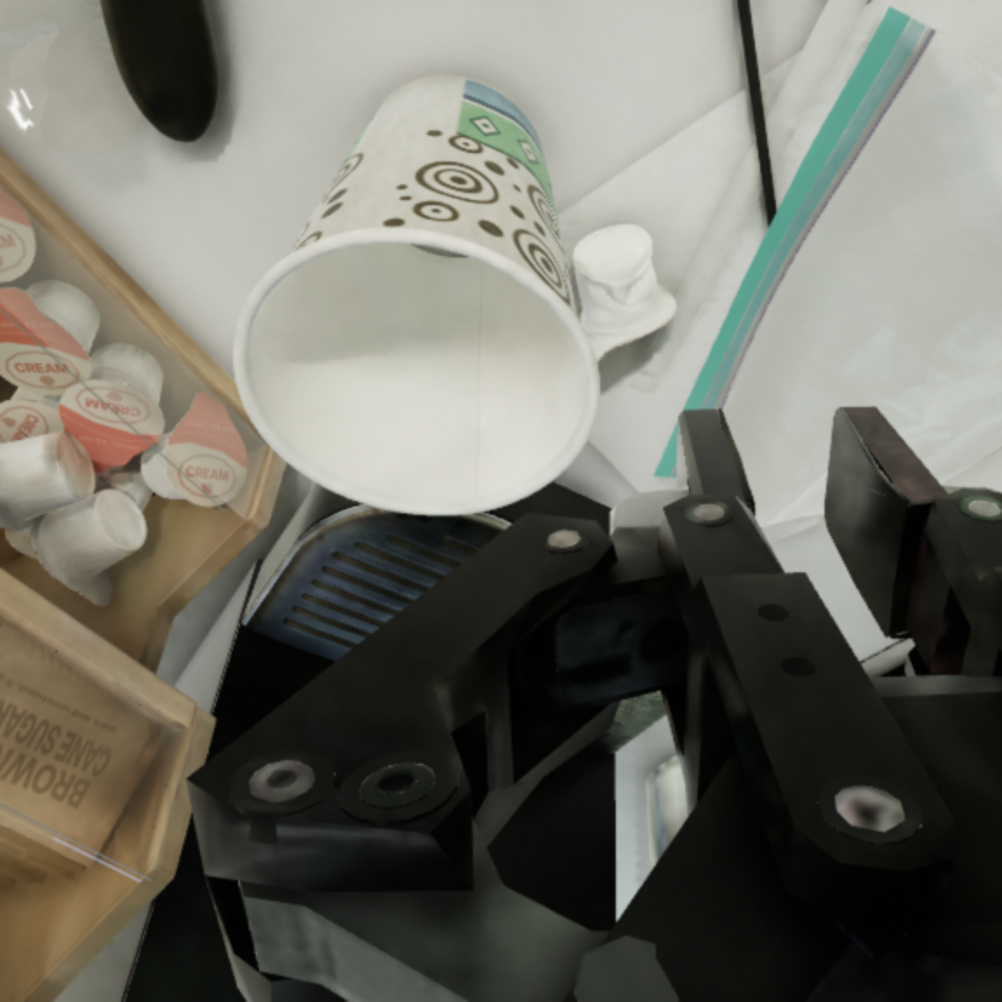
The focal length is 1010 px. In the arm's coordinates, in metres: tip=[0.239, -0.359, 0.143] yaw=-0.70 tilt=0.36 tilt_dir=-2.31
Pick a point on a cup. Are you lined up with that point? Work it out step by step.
Cup: pixel (395, 340)
Where the gripper would land: (689, 37)
Offset right in the image ≈ -0.089 m
Offset up in the image ≈ -0.070 m
Image right, in the arm's axes = (cos(yaw), sin(yaw)) = (cos(-0.70), sin(-0.70)) = (0.765, -0.644)
Image up, in the arm's axes = (-sin(yaw), cos(yaw)) = (0.644, 0.765)
Move = offset right × image right + offset up × image up = -0.089 × (0.765, -0.644) + (-0.070) × (0.644, 0.765) = (-0.113, 0.004) m
Target = tip + move = (0.239, -0.359) + (-0.113, 0.004) = (0.126, -0.355) m
Distance to move = √((-0.113)² + 0.004²) = 0.113 m
Lined up (within 0.02 m)? 0.113 ≥ 0.02, so no
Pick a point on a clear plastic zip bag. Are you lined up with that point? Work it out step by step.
Clear plastic zip bag: pixel (966, 176)
Where the gripper would land: (689, 37)
Offset right in the image ≈ 0.078 m
Offset up in the image ≈ -0.026 m
Image right, in the arm's axes = (cos(yaw), sin(yaw)) = (cos(-0.70), sin(-0.70)) = (0.765, -0.644)
Image up, in the arm's axes = (-sin(yaw), cos(yaw)) = (0.644, 0.765)
Move = offset right × image right + offset up × image up = 0.078 × (0.765, -0.644) + (-0.026) × (0.644, 0.765) = (0.043, -0.070) m
Target = tip + move = (0.239, -0.359) + (0.043, -0.070) = (0.282, -0.429) m
Distance to move = √(0.043² + (-0.070)²) = 0.082 m
Lined up (within 0.02 m)? 0.082 ≥ 0.02, so no
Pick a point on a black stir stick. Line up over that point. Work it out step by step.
Black stir stick: pixel (750, 54)
Where the gripper would land: (689, 37)
Offset right in the image ≈ 0.018 m
Offset up in the image ≈ -0.002 m
Image right, in the arm's axes = (cos(yaw), sin(yaw)) = (cos(-0.70), sin(-0.70)) = (0.765, -0.644)
Image up, in the arm's axes = (-sin(yaw), cos(yaw)) = (0.644, 0.765)
Move = offset right × image right + offset up × image up = 0.018 × (0.765, -0.644) + (-0.002) × (0.644, 0.765) = (0.012, -0.013) m
Target = tip + move = (0.239, -0.359) + (0.012, -0.013) = (0.251, -0.372) m
Distance to move = √(0.012² + (-0.013)²) = 0.018 m
Lined up before moving (within 0.02 m)? 0.018 < 0.02, so yes
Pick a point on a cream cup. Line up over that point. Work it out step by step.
Cream cup: pixel (75, 550)
Where the gripper would land: (689, 37)
Offset right in the image ≈ -0.218 m
Offset up in the image ≈ -0.157 m
Image right, in the arm's axes = (cos(yaw), sin(yaw)) = (cos(-0.70), sin(-0.70)) = (0.765, -0.644)
Image up, in the arm's axes = (-sin(yaw), cos(yaw)) = (0.644, 0.765)
Move = offset right × image right + offset up × image up = -0.218 × (0.765, -0.644) + (-0.157) × (0.644, 0.765) = (-0.268, 0.020) m
Target = tip + move = (0.239, -0.359) + (-0.268, 0.020) = (-0.029, -0.339) m
Distance to move = √((-0.268)² + 0.020²) = 0.269 m
Lined up before moving (within 0.02 m)? 0.269 ≥ 0.02, so no
